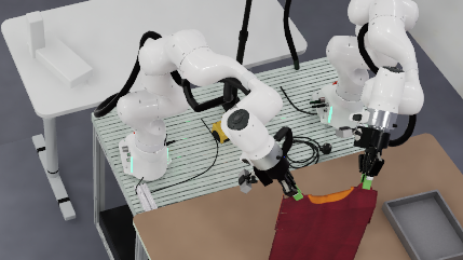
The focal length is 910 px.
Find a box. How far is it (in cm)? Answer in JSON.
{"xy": [441, 237], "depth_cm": 310.8}
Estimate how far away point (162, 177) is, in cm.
341.6
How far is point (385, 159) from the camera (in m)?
3.322
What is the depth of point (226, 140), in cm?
351.5
